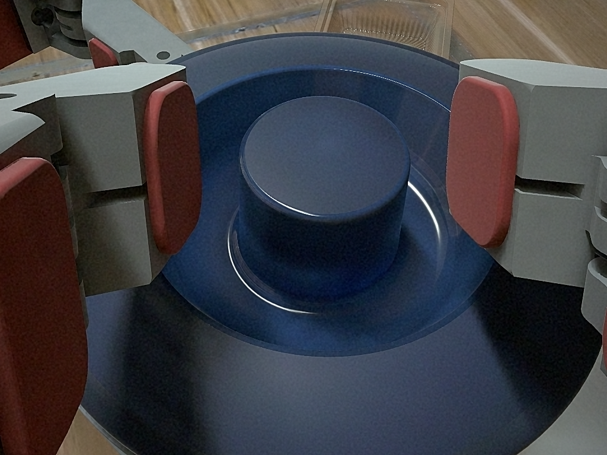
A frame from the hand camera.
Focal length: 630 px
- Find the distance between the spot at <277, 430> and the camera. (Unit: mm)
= 132
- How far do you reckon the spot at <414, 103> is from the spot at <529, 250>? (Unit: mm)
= 94
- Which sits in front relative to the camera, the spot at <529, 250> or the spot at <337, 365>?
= spot at <529, 250>
